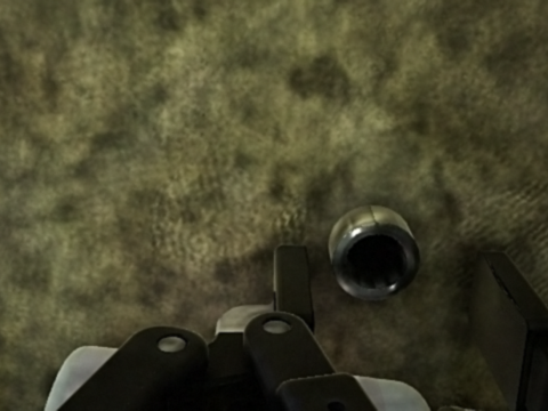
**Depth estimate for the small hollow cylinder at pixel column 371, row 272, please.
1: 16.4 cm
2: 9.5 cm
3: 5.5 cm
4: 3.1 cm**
1

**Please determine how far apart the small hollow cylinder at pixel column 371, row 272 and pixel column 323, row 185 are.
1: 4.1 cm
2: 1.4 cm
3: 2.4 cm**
3

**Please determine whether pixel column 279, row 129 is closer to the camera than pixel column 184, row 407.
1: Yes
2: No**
2

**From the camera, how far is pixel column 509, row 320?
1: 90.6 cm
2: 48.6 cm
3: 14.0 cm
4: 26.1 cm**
3

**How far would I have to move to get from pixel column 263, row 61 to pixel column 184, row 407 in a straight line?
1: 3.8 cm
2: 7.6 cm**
2

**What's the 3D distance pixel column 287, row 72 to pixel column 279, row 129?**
1.3 cm.

